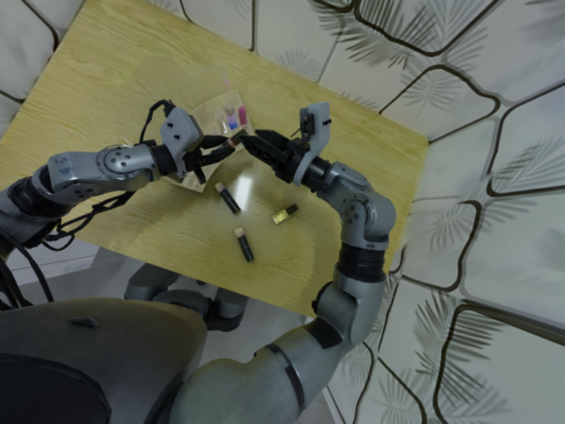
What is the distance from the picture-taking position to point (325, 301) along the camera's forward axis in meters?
0.264

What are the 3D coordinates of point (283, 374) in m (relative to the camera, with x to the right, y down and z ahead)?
(0.001, 0.154, 0.183)

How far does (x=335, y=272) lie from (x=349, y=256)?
0.035m

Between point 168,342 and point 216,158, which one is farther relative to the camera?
point 216,158

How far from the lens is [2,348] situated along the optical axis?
0.147 m

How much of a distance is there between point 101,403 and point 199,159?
0.298 metres

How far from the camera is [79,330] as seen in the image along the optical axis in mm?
174

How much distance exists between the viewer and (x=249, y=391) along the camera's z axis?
16.5 cm

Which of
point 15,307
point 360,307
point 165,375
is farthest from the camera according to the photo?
point 15,307

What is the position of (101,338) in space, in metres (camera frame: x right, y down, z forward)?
(-0.163, 0.113, 0.173)

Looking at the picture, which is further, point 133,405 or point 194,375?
point 194,375

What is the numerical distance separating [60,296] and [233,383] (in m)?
1.494

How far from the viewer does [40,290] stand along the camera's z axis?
3.409 ft

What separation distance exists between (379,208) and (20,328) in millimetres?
358

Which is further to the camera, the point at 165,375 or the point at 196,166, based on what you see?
the point at 196,166

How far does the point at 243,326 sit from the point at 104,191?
45.13 inches

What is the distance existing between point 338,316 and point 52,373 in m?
0.262

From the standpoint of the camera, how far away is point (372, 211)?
0.735 feet

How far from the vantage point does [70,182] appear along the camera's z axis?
243mm

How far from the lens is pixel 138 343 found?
0.180 metres

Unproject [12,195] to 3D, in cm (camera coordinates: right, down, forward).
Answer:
(-35.4, -2.2, 25.3)

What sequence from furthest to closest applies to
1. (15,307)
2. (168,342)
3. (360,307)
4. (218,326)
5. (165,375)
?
1. (218,326)
2. (15,307)
3. (360,307)
4. (168,342)
5. (165,375)

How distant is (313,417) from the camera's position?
1193 mm
